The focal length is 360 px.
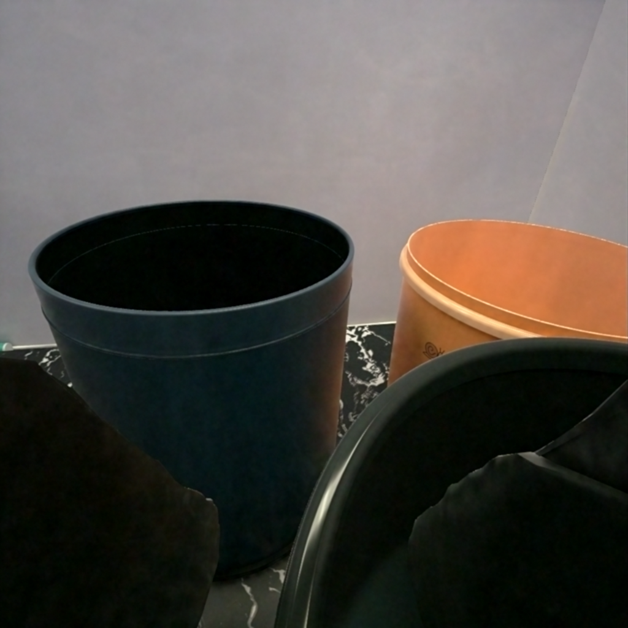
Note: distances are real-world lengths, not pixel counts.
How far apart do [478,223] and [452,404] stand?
1.041ft

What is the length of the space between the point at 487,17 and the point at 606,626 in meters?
0.637

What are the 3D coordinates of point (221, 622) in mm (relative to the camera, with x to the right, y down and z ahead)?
(-74, 245, 285)

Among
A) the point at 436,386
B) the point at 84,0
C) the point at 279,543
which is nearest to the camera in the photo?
the point at 436,386

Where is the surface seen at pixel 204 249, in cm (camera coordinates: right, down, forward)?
(-11.7, -6.8, 38.3)

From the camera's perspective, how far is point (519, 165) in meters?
0.585

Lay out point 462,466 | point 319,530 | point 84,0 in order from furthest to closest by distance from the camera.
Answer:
point 84,0 > point 462,466 > point 319,530

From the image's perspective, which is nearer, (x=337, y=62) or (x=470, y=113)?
(x=337, y=62)

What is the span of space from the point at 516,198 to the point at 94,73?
639 millimetres

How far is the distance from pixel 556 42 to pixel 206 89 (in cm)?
48.4

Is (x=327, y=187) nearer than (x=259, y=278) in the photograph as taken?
No

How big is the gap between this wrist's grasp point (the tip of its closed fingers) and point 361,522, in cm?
6.3

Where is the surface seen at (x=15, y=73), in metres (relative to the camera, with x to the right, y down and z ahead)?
(-0.338, -0.273, 0.407)

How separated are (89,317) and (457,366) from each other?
6.90 inches

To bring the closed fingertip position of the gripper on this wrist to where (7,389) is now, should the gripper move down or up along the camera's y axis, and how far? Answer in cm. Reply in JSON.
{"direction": "up", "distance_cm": 3.6}

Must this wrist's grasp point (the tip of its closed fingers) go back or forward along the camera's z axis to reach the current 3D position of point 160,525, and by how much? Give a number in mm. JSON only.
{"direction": "back", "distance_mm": 28}

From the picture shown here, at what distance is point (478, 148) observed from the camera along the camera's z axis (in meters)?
0.557

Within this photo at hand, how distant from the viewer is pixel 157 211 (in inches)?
13.49

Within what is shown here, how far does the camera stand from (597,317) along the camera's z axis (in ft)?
1.252

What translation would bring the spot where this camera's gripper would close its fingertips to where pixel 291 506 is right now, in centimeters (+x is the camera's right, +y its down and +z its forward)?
(-1.9, 11.8, 21.9)

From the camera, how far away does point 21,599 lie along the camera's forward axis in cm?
2.7

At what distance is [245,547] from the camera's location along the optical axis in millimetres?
294

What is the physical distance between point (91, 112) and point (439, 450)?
20.82 inches

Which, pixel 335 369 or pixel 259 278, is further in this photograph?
pixel 259 278

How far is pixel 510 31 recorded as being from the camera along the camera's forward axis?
19.00 inches

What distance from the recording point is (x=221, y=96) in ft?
1.500

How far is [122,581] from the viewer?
0.042 m
